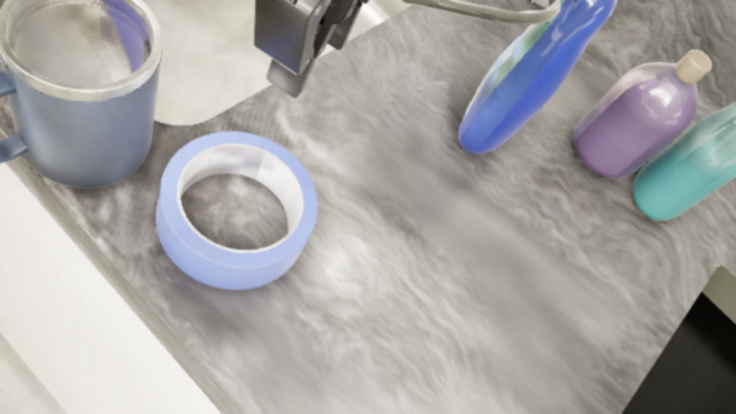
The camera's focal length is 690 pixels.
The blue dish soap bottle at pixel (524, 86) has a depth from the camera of 20 in.
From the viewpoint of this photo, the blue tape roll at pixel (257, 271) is 18 in away.
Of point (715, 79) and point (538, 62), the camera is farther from point (715, 79).
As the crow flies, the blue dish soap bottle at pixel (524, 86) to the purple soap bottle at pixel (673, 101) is 6 in.
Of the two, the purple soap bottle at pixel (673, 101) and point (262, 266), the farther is the purple soap bottle at pixel (673, 101).
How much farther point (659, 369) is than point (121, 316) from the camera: 15 in.
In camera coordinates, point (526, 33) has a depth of 20 in.
